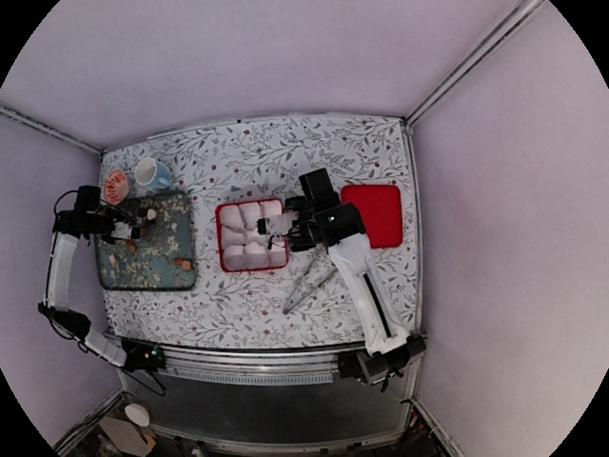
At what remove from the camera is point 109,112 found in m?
0.45

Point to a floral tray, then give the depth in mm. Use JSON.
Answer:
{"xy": [162, 246], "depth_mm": 625}

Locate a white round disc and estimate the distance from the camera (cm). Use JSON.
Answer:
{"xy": [136, 415], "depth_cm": 58.1}

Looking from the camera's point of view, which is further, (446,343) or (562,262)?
(446,343)

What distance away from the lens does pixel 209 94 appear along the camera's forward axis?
51.9 centimetres

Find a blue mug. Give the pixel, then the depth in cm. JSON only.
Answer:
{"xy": [158, 179], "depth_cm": 54.5}

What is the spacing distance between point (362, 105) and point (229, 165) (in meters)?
0.45

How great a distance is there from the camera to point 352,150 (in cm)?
66.1

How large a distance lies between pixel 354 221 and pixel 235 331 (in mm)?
522

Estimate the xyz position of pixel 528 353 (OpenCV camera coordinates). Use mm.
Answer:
(434, 242, 245)

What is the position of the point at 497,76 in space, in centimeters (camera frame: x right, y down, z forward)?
(40.5, -31.9, 28.7)

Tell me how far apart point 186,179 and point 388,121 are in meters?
0.67

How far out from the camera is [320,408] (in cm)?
64.1

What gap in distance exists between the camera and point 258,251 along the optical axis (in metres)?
0.64

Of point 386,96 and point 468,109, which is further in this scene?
point 386,96

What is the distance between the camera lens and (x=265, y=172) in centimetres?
65.0

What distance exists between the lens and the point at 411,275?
0.66 metres

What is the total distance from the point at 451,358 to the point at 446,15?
2.751 ft

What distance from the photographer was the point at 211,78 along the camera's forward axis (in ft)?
1.48

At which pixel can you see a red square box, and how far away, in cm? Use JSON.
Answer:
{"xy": [223, 267], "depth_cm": 60.1}

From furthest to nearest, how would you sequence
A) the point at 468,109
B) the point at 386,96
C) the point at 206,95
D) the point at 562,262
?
the point at 386,96, the point at 206,95, the point at 468,109, the point at 562,262
